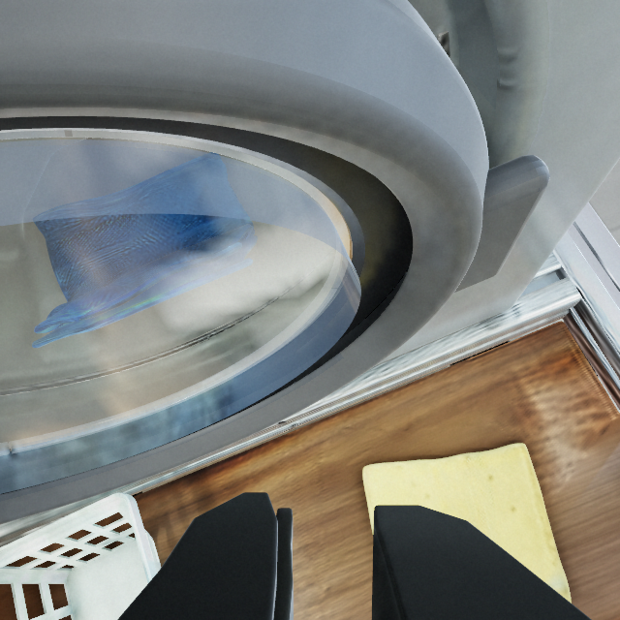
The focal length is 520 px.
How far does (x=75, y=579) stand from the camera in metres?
0.332

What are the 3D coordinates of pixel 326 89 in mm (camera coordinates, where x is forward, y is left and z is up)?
(65, -2, 28)

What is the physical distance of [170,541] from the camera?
33.5 cm

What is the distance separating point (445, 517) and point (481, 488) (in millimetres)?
276

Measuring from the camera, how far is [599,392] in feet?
1.095

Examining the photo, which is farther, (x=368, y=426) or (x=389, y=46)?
(x=368, y=426)

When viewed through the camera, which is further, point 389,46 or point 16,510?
point 16,510

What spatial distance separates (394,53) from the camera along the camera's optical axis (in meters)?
0.074

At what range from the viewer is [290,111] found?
0.213 ft

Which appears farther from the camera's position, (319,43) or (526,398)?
(526,398)

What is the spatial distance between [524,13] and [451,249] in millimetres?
53

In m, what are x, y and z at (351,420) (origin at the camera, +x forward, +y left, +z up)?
(0.347, -0.027, -0.074)

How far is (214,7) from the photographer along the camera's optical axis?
55 mm

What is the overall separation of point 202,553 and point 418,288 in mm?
120

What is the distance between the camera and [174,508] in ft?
1.121

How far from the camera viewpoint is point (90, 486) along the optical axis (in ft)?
0.753

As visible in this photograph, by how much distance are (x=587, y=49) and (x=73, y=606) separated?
1.262 feet
